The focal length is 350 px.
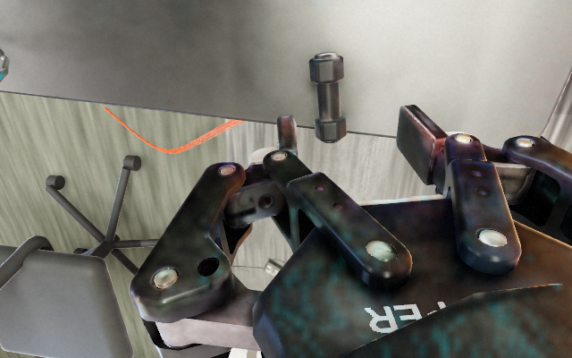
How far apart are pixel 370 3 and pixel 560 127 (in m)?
1.055

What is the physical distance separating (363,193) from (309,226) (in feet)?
3.568

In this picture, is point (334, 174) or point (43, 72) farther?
point (334, 174)

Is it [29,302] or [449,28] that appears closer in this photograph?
[449,28]

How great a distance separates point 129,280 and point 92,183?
1.630 ft

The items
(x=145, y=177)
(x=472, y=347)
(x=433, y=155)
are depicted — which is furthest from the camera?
(x=145, y=177)

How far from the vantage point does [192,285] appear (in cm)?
7.7

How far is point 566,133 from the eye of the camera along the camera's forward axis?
977mm

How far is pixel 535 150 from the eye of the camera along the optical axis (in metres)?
0.114

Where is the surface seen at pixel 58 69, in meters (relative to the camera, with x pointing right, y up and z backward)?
(-0.161, 0.078, -0.247)

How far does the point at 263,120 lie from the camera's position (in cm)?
24.2

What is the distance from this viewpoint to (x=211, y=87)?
237mm

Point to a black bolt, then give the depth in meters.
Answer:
(332, 123), 0.216 meters

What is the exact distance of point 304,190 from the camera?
0.097 m

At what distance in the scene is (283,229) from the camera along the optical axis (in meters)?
0.124

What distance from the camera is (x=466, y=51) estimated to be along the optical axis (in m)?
0.204

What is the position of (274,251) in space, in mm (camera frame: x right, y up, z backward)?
(-43, -282, -1345)

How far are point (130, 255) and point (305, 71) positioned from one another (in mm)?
1474
